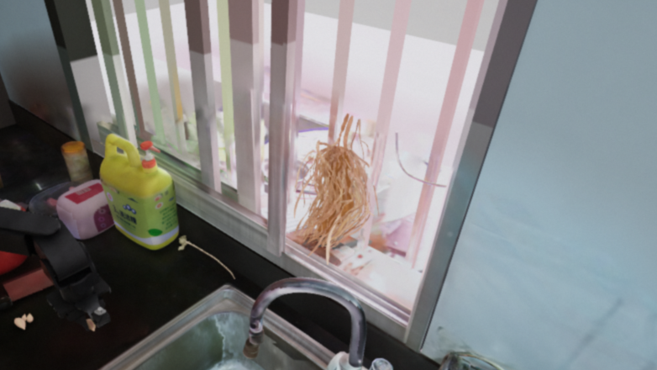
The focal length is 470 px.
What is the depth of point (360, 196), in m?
1.002
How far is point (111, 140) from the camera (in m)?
1.126
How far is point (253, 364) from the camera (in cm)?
116.6
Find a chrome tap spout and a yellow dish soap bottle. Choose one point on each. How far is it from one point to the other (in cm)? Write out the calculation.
Chrome tap spout: at (345, 296), depth ≈ 72.7 cm
Yellow dish soap bottle: at (146, 204), depth ≈ 112.1 cm
Offset across the image ≈ 45.4 cm
Depth offset = 112.1 − 72.7 = 39.4 cm
Straight-line distance = √(offset across the image² + depth offset²) = √(45.4² + 39.4²) = 60.1 cm
